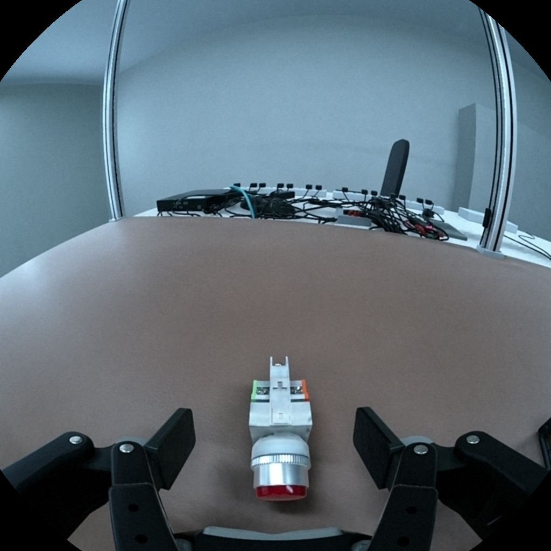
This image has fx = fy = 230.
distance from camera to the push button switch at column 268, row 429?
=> approximately 94mm
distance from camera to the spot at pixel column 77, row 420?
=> approximately 103mm
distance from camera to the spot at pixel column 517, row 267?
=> approximately 345mm
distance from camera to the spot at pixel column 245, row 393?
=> approximately 149mm
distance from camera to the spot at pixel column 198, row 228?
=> approximately 522mm
